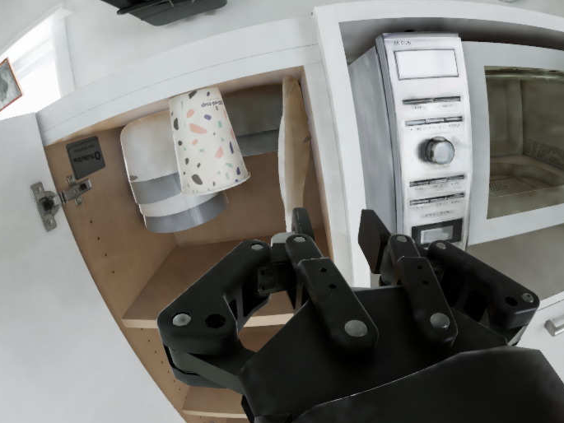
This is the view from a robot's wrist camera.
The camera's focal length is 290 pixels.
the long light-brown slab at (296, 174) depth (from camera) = 0.44 metres.
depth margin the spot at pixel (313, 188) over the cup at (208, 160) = 0.31 metres.
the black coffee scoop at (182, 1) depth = 0.38 metres.
